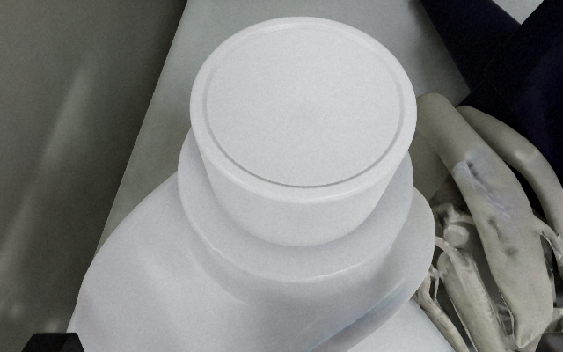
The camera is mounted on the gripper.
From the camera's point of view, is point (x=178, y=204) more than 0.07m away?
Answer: Yes
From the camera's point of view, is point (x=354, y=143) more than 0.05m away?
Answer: Yes
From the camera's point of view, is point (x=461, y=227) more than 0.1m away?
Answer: Yes
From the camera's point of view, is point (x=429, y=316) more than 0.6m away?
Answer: No
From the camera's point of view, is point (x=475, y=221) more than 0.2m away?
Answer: Yes
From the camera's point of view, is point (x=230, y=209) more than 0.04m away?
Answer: Yes
